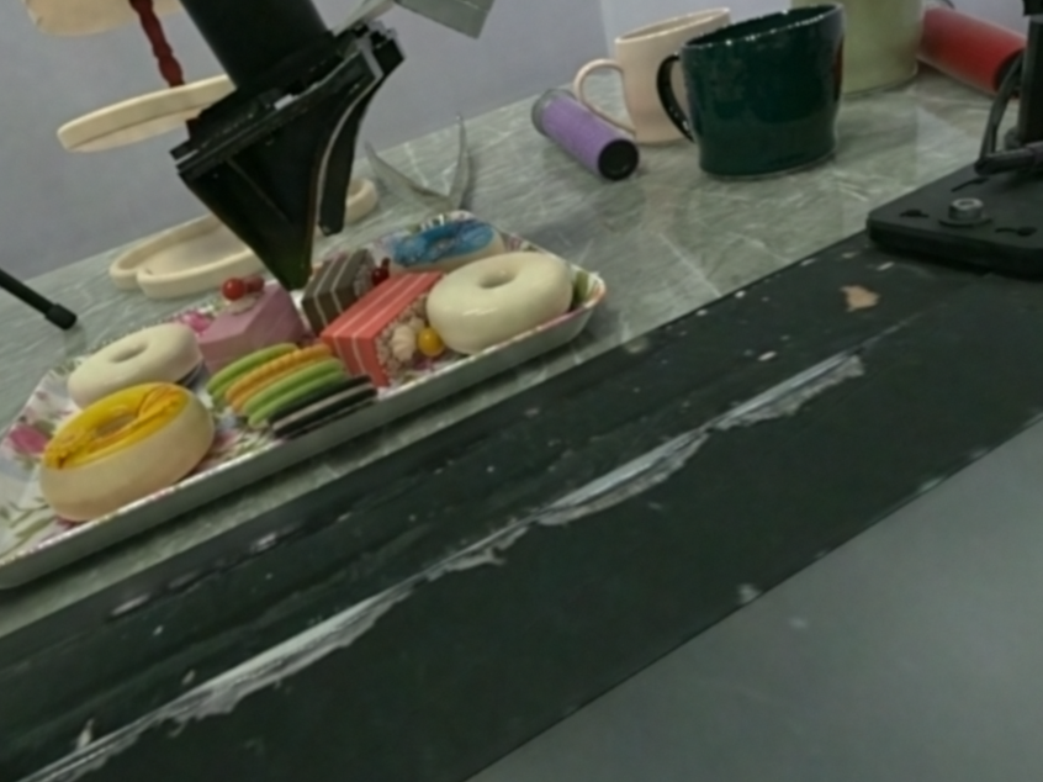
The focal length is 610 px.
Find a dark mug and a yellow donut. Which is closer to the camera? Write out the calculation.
Dark mug: pixel (793, 57), depth: about 34.6 cm
Yellow donut: pixel (148, 456), depth: about 24.9 cm
Comparison: 24.9 < 34.6
Answer: yellow donut
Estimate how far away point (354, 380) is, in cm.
23.6
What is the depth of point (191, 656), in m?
0.18
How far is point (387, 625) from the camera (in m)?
0.17
